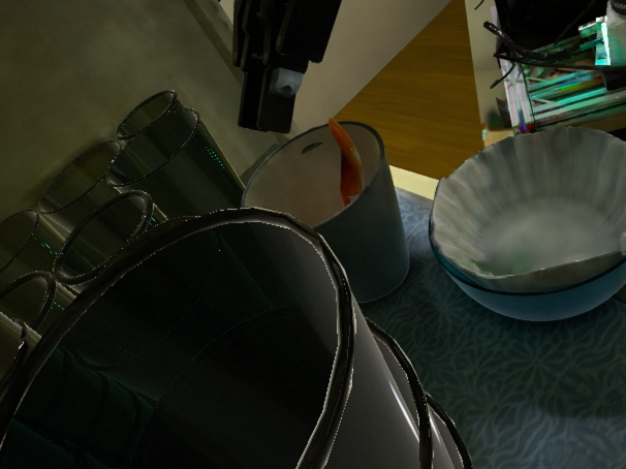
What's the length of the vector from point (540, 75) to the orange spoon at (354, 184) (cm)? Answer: 94.9 cm
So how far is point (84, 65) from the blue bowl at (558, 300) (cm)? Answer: 40.6 cm
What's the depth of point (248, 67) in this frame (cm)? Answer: 33.8 cm
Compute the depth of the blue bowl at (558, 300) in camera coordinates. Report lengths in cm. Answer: 23.9 cm
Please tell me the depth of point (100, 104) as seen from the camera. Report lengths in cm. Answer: 43.6 cm
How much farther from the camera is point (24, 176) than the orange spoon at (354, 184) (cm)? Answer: 15.3 cm
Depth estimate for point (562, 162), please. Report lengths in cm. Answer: 30.1 cm
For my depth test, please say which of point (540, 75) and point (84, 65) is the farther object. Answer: Point (540, 75)
